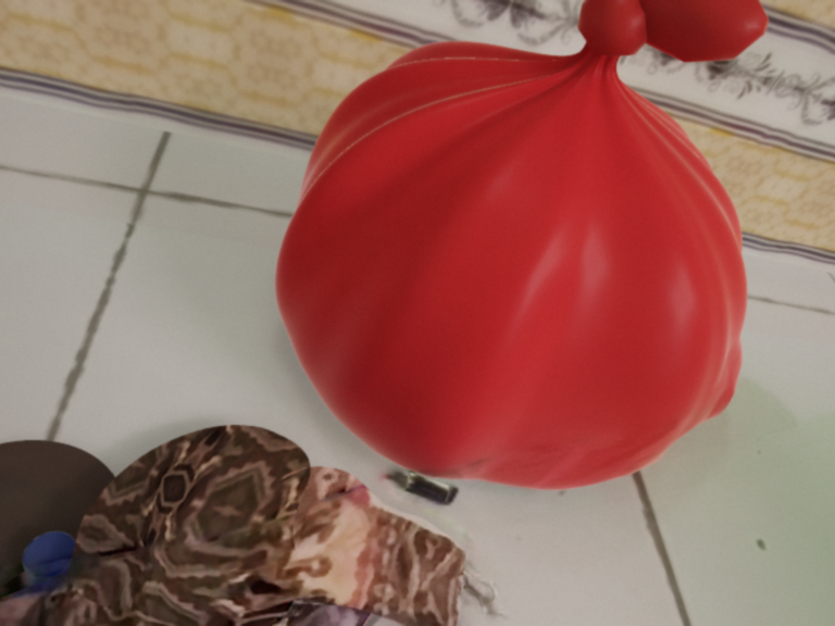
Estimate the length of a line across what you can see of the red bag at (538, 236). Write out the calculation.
True size ~ 20.4 cm
Edge pixels: (291, 217), (742, 252)
Apparent size = sqrt((742 - 291)**2 + (252 - 217)**2) = 452 px
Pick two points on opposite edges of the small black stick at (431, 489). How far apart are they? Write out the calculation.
True size ~ 2.1 cm
Edge pixels: (406, 481), (447, 495)
Apparent size = sqrt((447 - 406)**2 + (495 - 481)**2) = 43 px
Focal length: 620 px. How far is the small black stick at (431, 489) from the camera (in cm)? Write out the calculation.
Distance = focal length * true size / apparent size = 620 * 2.1 / 43 = 30.3 cm
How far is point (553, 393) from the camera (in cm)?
26.6
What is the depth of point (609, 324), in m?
0.254
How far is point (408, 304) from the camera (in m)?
0.243
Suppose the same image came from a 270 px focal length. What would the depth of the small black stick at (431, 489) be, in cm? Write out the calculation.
Distance = focal length * true size / apparent size = 270 * 2.1 / 43 = 13.2 cm
